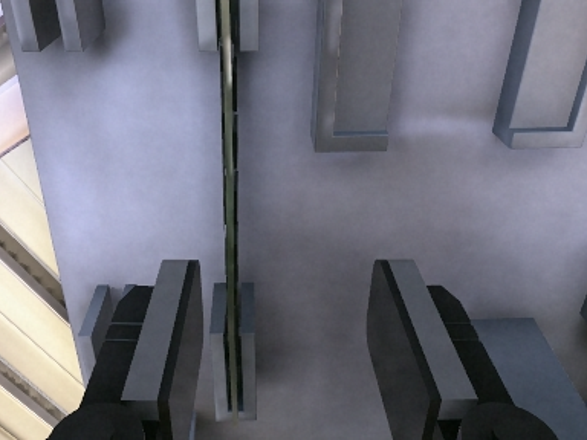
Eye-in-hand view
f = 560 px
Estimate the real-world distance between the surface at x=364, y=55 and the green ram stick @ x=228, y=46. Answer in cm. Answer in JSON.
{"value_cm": 3.8}
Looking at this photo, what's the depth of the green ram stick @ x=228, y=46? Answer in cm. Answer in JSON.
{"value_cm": 10.5}
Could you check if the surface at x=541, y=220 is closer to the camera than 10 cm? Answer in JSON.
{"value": false}
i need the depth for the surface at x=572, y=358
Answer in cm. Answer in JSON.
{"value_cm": 19.7}
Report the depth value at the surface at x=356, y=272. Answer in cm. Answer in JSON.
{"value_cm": 17.2}
